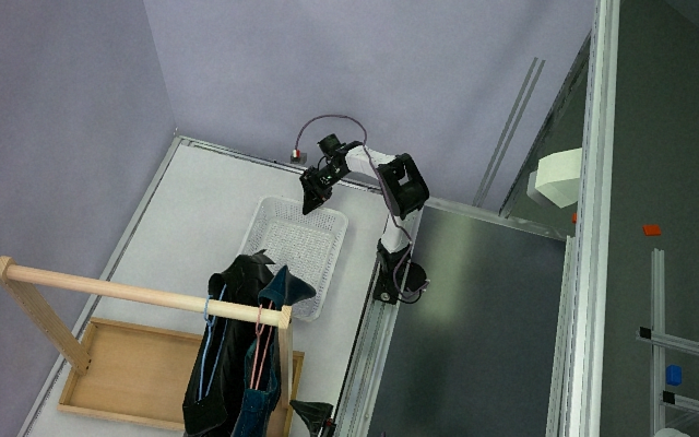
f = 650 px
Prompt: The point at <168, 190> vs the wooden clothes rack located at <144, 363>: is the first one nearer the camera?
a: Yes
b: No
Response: b

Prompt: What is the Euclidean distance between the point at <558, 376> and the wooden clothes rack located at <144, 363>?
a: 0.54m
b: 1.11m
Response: b

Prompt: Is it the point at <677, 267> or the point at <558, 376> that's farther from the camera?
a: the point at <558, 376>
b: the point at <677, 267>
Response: b

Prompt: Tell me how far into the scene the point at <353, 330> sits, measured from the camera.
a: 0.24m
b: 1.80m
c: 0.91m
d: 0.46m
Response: b

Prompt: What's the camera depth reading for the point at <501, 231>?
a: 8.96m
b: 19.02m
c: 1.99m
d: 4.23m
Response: c

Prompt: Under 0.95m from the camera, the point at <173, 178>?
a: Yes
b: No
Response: b

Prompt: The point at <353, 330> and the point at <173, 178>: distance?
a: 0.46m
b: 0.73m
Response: b

